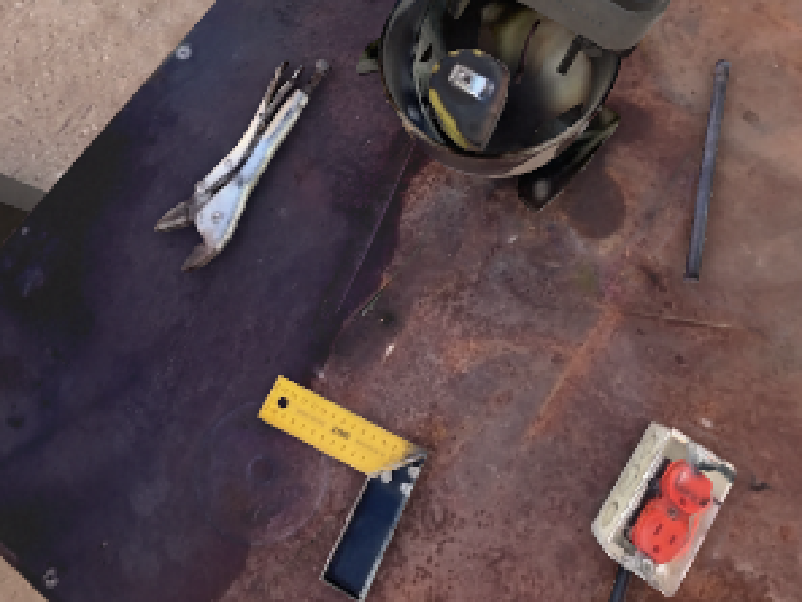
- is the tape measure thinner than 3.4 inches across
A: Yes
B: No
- A: Yes
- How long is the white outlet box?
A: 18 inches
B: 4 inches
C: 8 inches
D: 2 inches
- B: 4 inches
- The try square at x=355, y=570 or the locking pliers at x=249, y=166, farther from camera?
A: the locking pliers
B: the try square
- A: the locking pliers
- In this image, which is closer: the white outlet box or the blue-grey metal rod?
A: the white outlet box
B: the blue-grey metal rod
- A: the white outlet box
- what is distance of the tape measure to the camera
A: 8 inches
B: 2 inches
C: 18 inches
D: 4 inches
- C: 18 inches
